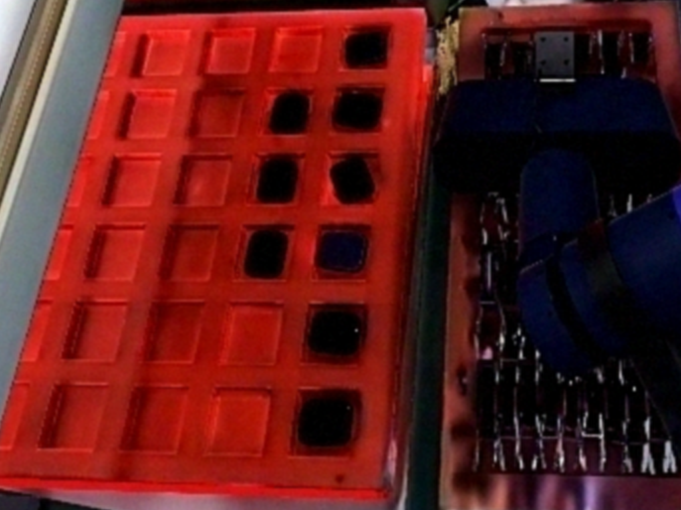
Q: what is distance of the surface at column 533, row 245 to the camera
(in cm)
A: 37.5
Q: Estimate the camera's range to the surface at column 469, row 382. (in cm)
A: 61.6
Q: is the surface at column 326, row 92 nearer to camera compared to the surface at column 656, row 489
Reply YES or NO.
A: NO
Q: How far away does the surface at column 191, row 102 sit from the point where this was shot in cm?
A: 74.1
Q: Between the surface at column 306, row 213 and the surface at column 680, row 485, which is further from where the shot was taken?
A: surface at column 306, row 213
